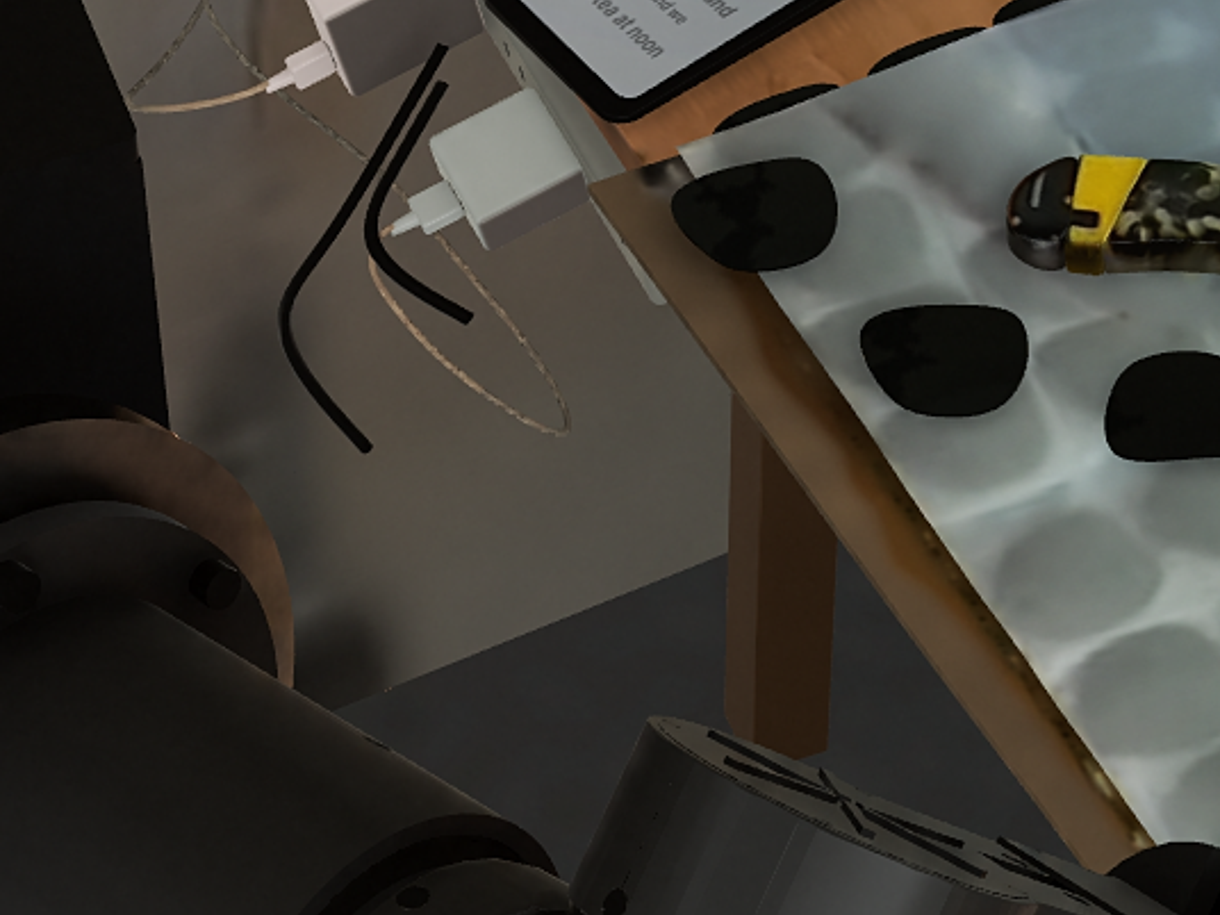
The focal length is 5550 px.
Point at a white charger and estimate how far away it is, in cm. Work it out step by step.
Position in the image: (490, 162)
Endpoints: (480, 111), (540, 225)
Span in the image = sqrt((540 - 480)^2 + (225 - 111)^2) = 129 px
Actual span ≈ 4.8 cm
Distance from the camera = focal length * actual span / span in the image = 5550 * 4.8 / 129 = 206.5 cm
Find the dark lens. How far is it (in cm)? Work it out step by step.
Position in the image: (979, 349)
Endpoints: (864, 360), (1028, 360)
Span in the image = 1028 - 864 = 164 px
Actual span ≈ 5.4 cm
Distance from the camera = focal length * actual span / span in the image = 5550 * 5.4 / 164 = 182.7 cm
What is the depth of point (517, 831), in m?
1.134
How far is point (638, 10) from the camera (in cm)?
199.1
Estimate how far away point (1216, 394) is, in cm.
181.1
